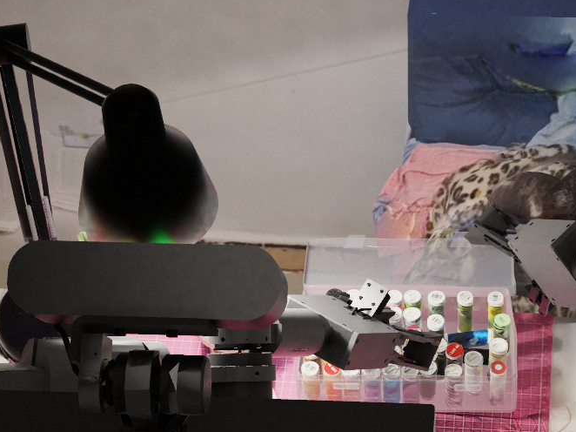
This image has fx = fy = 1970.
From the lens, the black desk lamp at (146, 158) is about 1.79 meters away.
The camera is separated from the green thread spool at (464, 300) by 2.15 meters.
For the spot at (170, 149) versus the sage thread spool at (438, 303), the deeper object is the sage thread spool at (438, 303).
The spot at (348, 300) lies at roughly 2.08 meters from the camera.
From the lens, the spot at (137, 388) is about 1.09 meters away.
